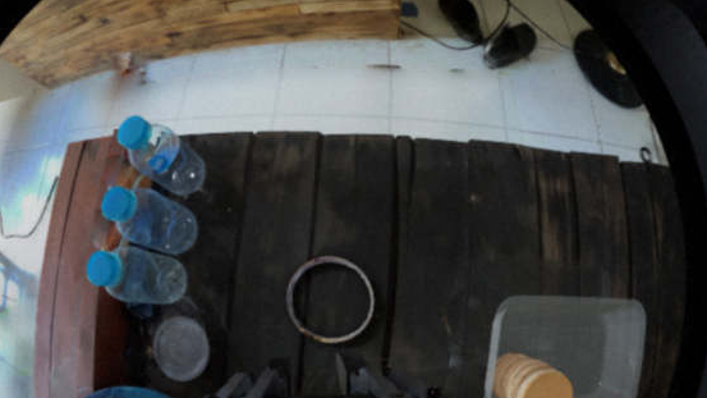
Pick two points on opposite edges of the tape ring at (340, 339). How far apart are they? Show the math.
True size ≈ 8.2 cm
Opposite edges: (330, 257), (330, 342)
Size in pixels = 342 - 257 = 85 px
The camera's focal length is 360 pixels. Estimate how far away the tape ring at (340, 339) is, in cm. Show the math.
Distance from the camera = focal length * true size / size in pixels = 360 * 8.2 / 85 = 34.7 cm
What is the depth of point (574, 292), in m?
0.30
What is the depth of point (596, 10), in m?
0.01
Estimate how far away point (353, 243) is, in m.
0.36
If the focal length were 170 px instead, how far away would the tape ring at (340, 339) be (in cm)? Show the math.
Distance from the camera = focal length * true size / size in pixels = 170 * 8.2 / 85 = 16.4 cm
